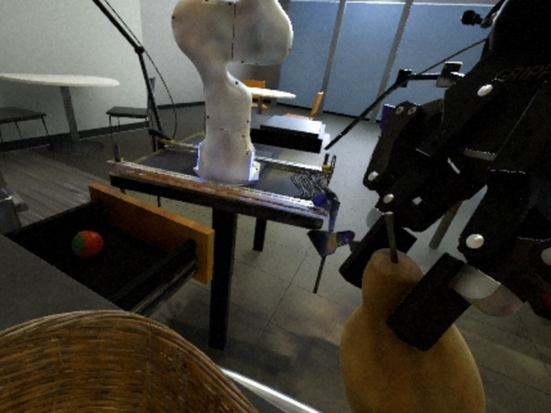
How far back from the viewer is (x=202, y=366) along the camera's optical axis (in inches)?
5.47

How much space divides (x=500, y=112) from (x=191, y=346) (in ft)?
0.603

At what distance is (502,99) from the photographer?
11.1 centimetres

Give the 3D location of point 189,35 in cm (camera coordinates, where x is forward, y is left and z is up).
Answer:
(49.8, 17.3, 33.8)

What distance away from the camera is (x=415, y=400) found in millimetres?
113

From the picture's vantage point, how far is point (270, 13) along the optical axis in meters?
0.501

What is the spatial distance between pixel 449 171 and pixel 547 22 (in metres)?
0.060

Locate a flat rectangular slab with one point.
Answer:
(274, 124)

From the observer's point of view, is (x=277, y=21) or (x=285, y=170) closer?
(x=277, y=21)

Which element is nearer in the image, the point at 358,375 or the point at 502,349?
the point at 358,375

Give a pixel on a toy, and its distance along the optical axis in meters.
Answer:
[83,248], 0.416 meters

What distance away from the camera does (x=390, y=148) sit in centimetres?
14.9

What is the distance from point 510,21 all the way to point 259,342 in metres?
1.248

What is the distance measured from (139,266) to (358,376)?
1.373 feet

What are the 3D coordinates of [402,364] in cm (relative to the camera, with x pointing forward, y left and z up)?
(11.4, -5.2, -6.6)

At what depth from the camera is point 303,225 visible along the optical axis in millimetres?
618

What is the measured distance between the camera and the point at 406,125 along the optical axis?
0.149 m

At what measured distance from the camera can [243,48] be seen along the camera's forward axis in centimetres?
52.6

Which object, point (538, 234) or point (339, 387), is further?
point (339, 387)
